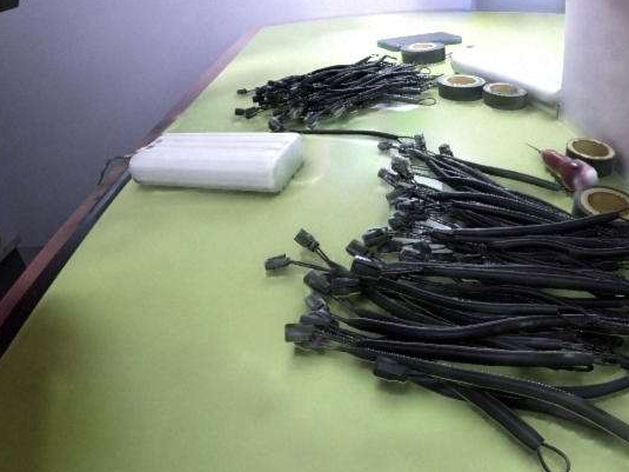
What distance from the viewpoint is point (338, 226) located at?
12.64 inches

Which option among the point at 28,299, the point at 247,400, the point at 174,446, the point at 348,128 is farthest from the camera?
the point at 348,128

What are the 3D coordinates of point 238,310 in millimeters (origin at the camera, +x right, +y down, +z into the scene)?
(-43, 43, 259)

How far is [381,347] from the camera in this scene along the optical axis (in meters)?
0.207

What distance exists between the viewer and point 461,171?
1.147 ft

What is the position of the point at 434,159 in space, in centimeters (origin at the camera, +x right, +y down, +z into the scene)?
(10.0, -6.2, 37.0)

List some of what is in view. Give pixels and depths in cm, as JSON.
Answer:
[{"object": "tape roll", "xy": [434, 51], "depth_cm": 65.6}]

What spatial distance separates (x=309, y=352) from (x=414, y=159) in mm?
229

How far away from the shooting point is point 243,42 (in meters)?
1.041

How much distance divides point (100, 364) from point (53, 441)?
54 mm

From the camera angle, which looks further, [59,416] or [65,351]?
[65,351]

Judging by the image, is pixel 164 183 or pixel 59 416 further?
pixel 164 183

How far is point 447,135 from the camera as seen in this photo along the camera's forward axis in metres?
0.433

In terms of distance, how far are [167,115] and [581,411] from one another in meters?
0.595

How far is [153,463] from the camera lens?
0.178 meters

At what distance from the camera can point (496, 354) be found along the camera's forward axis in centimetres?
18.4

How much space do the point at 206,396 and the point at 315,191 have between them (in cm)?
20.1

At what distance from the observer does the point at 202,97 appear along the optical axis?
2.143ft
